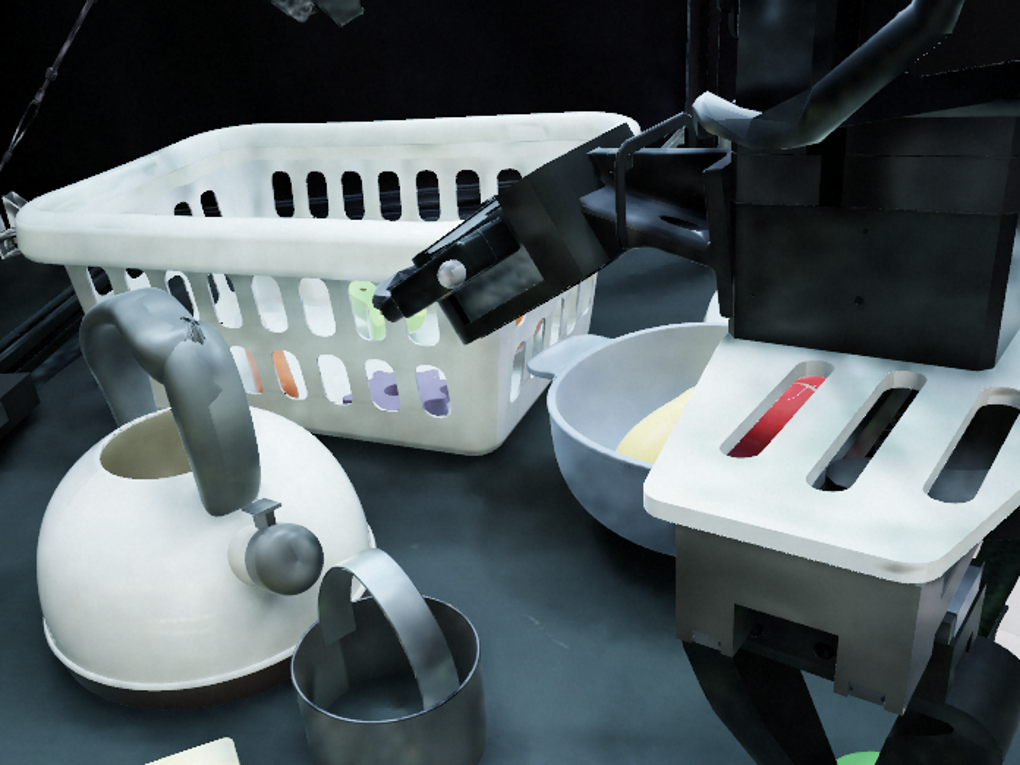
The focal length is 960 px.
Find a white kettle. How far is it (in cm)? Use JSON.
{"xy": [179, 607], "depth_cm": 29.9}
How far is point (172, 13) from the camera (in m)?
0.753
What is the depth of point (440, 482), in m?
0.419
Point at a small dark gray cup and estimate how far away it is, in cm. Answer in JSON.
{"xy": [336, 748], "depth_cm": 26.6}
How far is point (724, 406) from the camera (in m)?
0.168
